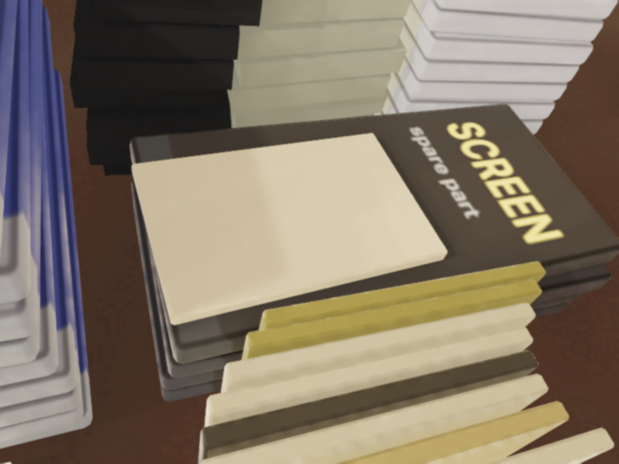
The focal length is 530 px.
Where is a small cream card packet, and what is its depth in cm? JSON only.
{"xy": [230, 218], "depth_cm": 16.1}
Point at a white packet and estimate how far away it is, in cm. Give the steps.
Position in the image: (568, 54)
Edges: (407, 26), (567, 64)
Apparent span = √((567 - 407)² + (64 - 26)²) = 164 px
Actual span ≈ 7.9 cm
Distance from the camera = focal length × actual span / apparent span = 530 × 7.9 / 164 = 25.5 cm
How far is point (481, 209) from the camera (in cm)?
19.2
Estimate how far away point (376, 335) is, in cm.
13.5
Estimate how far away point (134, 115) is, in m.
0.202
